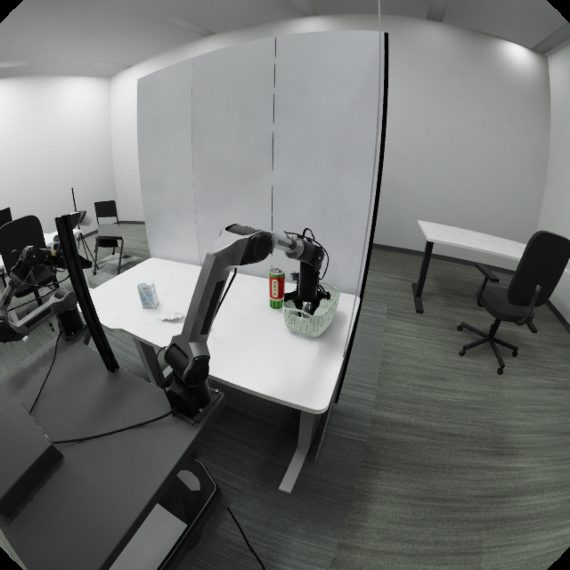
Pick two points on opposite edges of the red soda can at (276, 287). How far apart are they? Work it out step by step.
Real span ≈ 15.1 cm
Endpoints: (276, 268), (276, 309)
Span in pixels = 309 - 268 = 41 px
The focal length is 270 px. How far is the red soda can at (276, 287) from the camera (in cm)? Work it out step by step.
Depth = focal length * real span / span in pixels = 270 * 15.1 / 41 = 99.4 cm
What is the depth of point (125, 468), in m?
0.39
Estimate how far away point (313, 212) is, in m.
0.99
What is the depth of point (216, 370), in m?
0.70
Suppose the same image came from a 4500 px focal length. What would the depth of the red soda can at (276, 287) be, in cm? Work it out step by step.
Depth = focal length * real span / span in pixels = 4500 * 15.1 / 41 = 1657.3 cm
